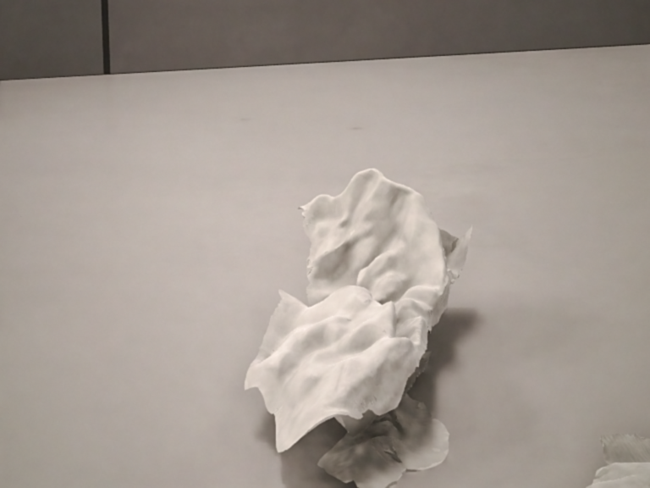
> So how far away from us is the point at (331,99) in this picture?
approximately 574 mm
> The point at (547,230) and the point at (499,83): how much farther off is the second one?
approximately 189 mm
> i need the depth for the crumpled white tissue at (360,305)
approximately 295 mm
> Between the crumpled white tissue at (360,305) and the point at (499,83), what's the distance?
approximately 328 mm
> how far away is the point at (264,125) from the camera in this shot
approximately 532 mm
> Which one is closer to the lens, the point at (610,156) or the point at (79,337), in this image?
the point at (79,337)
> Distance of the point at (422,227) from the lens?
approximately 323 mm
